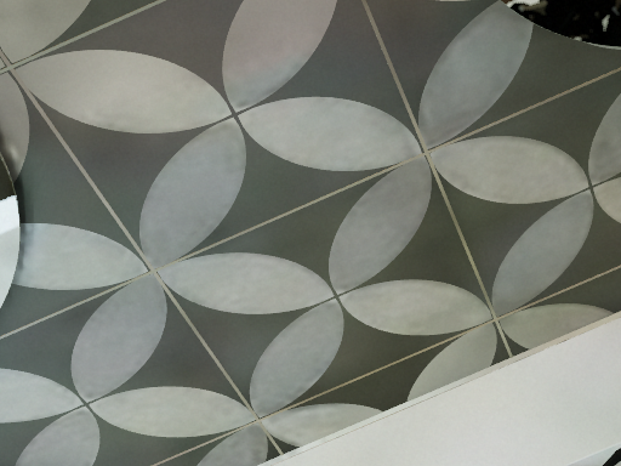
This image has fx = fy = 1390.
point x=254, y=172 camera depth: 101.6 centimetres
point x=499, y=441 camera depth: 120.3 centimetres
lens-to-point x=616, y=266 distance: 119.3 centimetres
